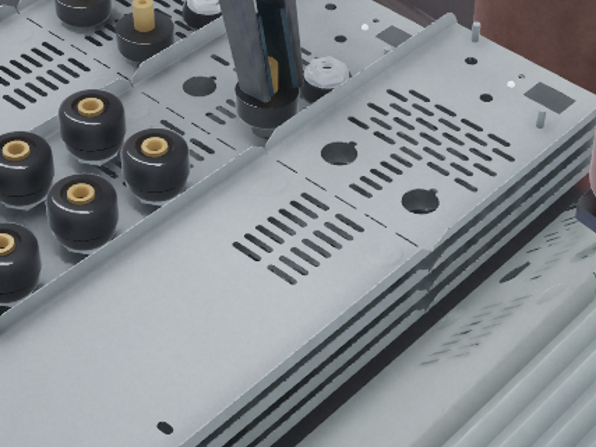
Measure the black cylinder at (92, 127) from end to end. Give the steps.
Real size ≈ 3.6 cm
Opposite edges: (92, 89), (92, 164)
Apparent size = 164 - 89 = 75 px
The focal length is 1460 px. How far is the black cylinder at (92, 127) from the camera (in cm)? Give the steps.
Depth = focal length · real size / apparent size = 1460 · 3.6 / 75 = 70.1 cm
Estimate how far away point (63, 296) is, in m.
0.62
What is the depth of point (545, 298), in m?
0.61
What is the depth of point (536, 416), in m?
0.56
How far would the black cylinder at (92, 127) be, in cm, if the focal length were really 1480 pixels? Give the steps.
Depth = focal length · real size / apparent size = 1480 · 3.6 / 75 = 71.0 cm
